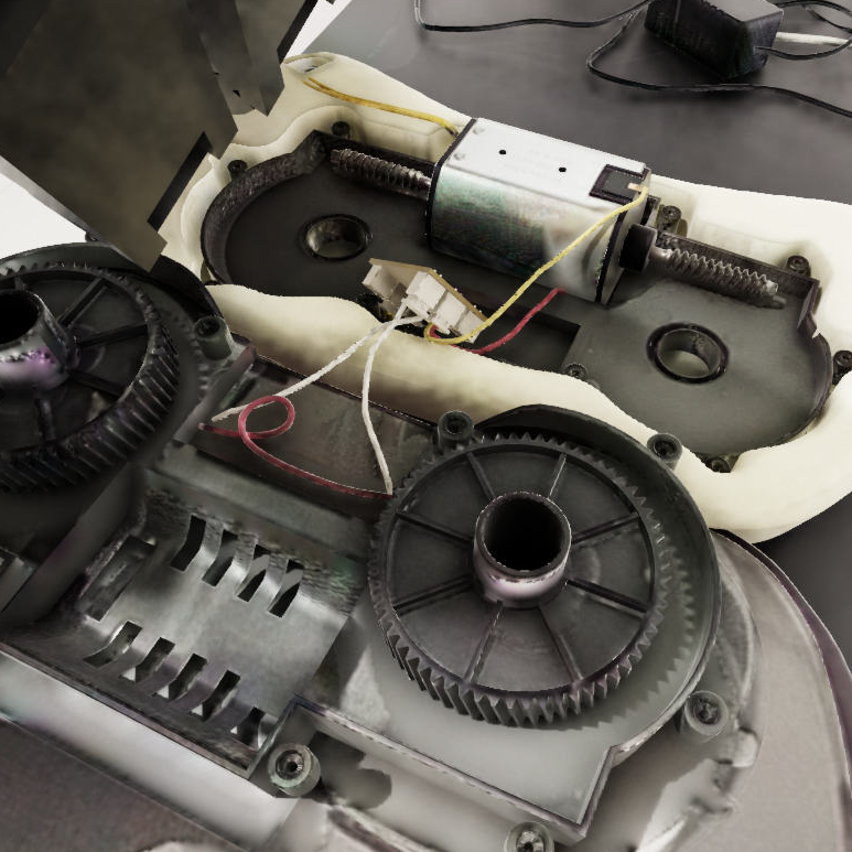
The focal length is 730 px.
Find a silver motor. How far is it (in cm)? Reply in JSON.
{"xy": [513, 175], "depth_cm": 24.7}
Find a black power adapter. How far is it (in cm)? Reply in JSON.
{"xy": [708, 28], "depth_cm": 41.4}
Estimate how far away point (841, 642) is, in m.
0.226
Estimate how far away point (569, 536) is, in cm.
14.8
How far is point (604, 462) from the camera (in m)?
0.171
